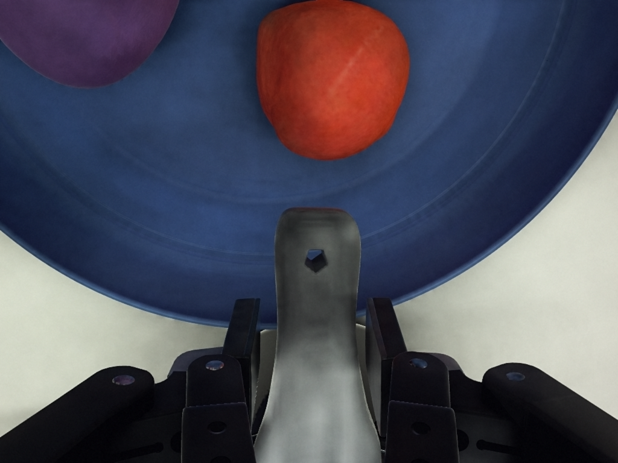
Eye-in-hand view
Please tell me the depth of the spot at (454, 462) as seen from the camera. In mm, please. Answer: Looks like 99 mm.
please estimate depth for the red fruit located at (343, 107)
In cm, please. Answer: Around 18.1 cm.
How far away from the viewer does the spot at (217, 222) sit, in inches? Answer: Roughly 9.7 in from the viewpoint.
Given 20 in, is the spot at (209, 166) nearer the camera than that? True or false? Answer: True.
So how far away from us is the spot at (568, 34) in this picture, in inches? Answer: Somewhere near 8.4 in.
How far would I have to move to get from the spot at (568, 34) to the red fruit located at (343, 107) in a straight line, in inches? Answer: Around 3.6 in, point to point.
